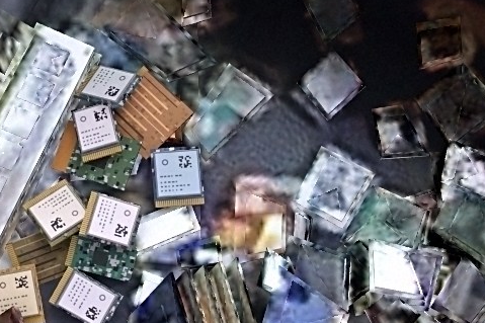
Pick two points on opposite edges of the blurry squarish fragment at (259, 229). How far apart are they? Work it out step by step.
True size ≈ 2.7 cm
Edge pixels: (259, 258), (261, 193)
Apparent size = √((261 - 259)² + (258 - 193)²) = 65 px
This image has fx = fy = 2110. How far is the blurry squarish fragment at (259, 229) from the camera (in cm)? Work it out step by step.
Distance = focal length · true size / apparent size = 2110 · 2.7 / 65 = 87.6 cm
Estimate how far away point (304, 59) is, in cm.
85.1
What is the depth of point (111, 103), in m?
0.846
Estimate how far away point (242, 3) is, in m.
0.859
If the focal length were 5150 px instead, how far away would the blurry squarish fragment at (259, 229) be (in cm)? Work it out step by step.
Distance = focal length · true size / apparent size = 5150 · 2.7 / 65 = 213.9 cm
